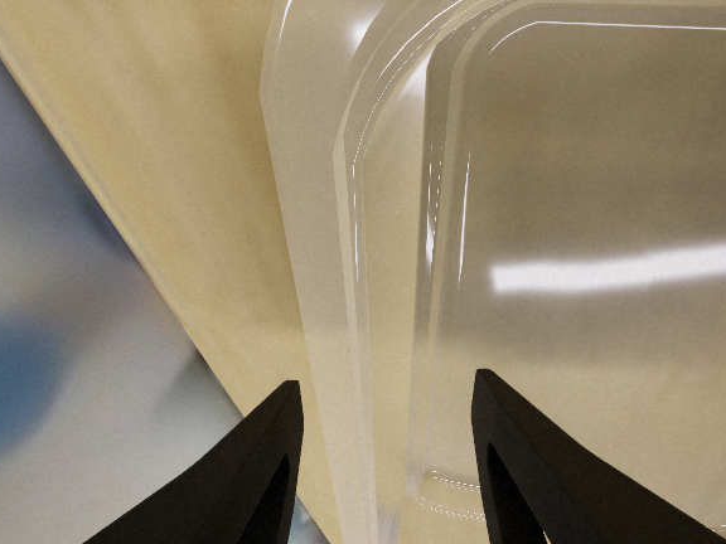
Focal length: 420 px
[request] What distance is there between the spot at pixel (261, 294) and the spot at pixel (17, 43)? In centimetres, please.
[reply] About 8.0cm
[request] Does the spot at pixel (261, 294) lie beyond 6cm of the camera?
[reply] Yes
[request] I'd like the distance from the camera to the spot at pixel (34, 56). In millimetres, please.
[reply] About 99mm
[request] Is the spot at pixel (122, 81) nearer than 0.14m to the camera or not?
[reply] Yes
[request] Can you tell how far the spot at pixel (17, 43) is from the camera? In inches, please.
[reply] About 3.9in
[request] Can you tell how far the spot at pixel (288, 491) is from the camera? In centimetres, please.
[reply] About 8.2cm
